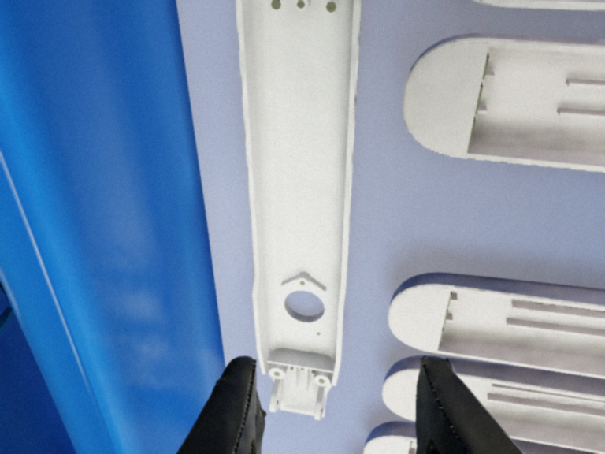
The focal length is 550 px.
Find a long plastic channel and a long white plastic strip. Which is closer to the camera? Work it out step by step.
Long plastic channel: at (303, 366), depth ≈ 18.6 cm
Long white plastic strip: at (462, 91), depth ≈ 12.0 cm
Compare the depths: 12.0 < 18.6
Answer: long white plastic strip
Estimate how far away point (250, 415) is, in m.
0.089
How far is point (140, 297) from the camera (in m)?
0.134
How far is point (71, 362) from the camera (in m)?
0.114
